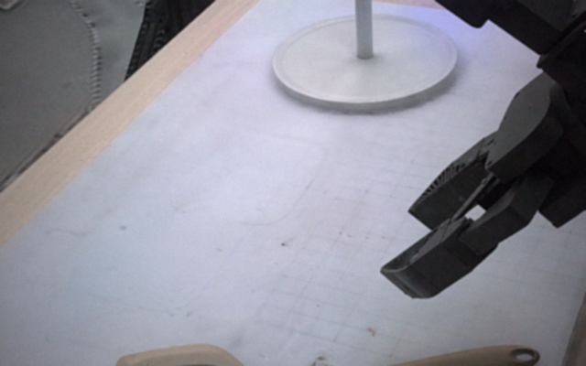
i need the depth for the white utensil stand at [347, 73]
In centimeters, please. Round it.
113 cm
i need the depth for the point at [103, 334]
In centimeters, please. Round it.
84 cm
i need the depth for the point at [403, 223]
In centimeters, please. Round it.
93 cm
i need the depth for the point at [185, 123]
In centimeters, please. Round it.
110 cm
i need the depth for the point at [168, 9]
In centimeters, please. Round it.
223 cm
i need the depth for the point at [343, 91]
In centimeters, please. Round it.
110 cm
